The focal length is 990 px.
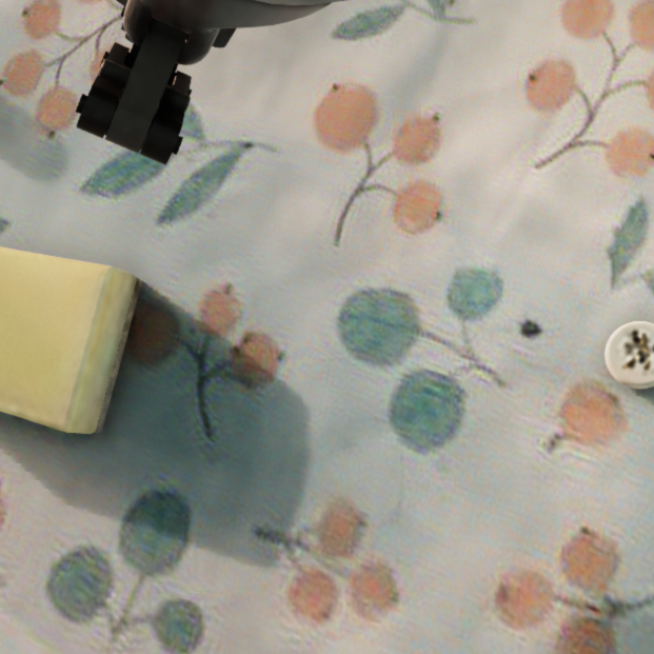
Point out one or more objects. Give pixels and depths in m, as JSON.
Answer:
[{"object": "yellow sponge", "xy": [70, 350], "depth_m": 0.399}]

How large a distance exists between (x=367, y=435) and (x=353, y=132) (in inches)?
4.92

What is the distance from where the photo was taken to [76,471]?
424 mm

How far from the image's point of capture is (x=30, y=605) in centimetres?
42.1

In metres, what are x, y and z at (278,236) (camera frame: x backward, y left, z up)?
(-0.414, 0.020, 0.038)

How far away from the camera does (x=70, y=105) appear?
450 mm

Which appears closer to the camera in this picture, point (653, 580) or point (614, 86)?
point (653, 580)

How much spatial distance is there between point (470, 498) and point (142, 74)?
0.209 metres

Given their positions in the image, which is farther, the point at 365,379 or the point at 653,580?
the point at 365,379

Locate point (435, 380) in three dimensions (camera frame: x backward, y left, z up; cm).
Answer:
(-38.8, -4.3, -2.1)

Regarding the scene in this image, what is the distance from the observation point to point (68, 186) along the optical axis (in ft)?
1.458

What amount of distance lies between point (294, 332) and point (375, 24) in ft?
0.434

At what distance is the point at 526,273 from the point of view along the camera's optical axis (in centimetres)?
38.5

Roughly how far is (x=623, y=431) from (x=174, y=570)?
18.7 cm

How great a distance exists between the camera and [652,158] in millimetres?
377

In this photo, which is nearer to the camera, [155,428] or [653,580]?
[653,580]

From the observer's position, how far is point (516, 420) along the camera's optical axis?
14.86 inches

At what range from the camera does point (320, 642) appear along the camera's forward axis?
0.385 meters
